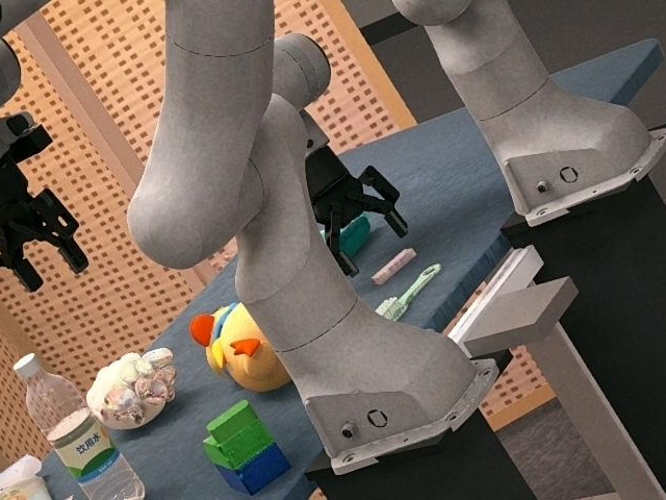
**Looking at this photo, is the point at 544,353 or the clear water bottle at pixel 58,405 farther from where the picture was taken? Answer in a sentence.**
The point at 544,353 sits farther back.

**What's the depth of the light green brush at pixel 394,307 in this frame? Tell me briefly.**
2.5m from the camera.

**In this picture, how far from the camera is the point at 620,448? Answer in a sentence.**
It's 3.2m away.

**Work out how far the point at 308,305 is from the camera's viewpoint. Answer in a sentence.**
That's 2.1m.

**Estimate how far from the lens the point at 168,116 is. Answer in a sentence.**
It's 2.0m away.

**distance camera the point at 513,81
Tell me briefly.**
Estimated at 2.4m.

